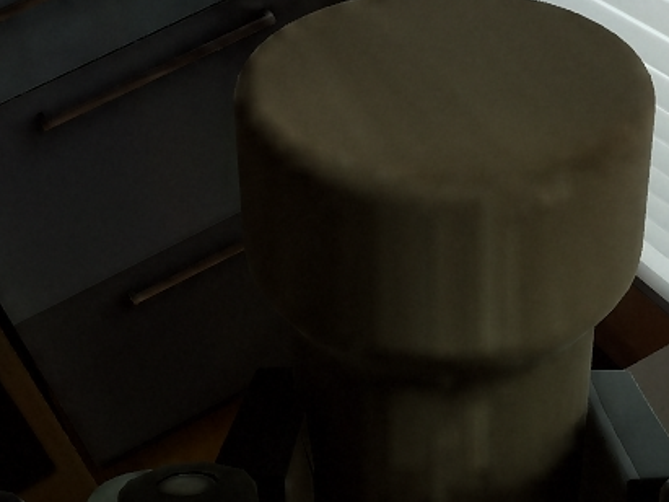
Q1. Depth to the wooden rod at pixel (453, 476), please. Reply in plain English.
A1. Relative to the camera, the wooden rod at pixel (453, 476) sits at a depth of 0.13 m.

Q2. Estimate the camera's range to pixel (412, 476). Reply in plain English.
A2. Seen from the camera, pixel (412, 476) lies at a depth of 0.13 m.

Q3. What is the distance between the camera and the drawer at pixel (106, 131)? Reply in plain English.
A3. The drawer at pixel (106, 131) appears at a camera distance of 1.75 m.

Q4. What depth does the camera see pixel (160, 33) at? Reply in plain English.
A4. Pixel (160, 33) sits 1.71 m from the camera.

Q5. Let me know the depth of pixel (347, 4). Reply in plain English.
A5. Pixel (347, 4) lies at roughly 0.13 m from the camera.

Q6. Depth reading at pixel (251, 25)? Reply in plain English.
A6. Looking through the camera, pixel (251, 25) is about 1.73 m away.

